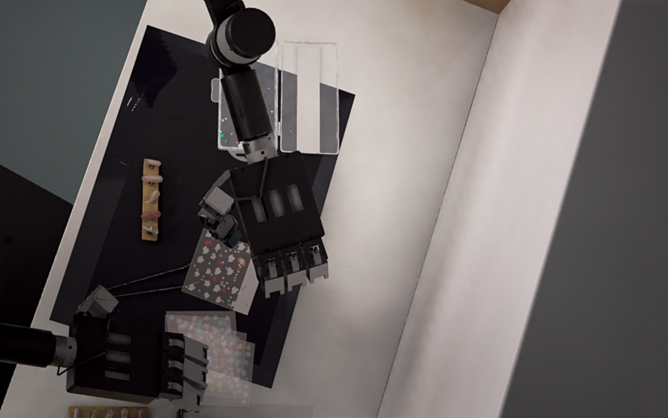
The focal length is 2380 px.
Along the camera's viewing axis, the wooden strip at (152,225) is 3.4 m out.
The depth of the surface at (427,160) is 3.5 m.
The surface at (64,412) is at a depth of 3.3 m.
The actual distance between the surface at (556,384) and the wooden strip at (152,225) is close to 0.6 m.
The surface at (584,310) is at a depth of 3.5 m.
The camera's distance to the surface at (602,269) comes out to 3.5 m.
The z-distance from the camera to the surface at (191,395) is 3.3 m.
